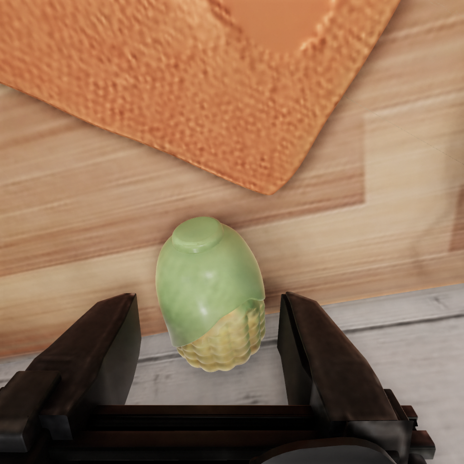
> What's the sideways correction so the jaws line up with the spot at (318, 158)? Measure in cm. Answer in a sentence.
The left/right displacement of the spot at (318, 158) relative to the tool tip is 4 cm right.
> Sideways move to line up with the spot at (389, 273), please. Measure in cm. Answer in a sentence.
The side-to-side move that centers the gripper on the spot at (389, 273) is 7 cm right.
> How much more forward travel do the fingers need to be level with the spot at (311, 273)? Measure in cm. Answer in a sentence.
The fingertips would draw level with the spot at (311, 273) after a forward move of 2 cm.
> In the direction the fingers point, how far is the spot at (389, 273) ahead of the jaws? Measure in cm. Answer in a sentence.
The approach depth from the fingertips to the spot at (389, 273) is about 2 cm.
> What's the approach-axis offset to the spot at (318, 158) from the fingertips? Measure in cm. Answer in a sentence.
The fingertips would draw level with the spot at (318, 158) after a forward move of 1 cm.
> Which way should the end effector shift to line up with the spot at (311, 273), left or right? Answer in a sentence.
To grasp the spot at (311, 273), the jaws have to slide right.
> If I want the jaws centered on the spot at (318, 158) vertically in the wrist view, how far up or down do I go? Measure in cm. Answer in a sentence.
In the tool frame, the up-or-down offset from the tool line to the spot at (318, 158) is 5 cm up.
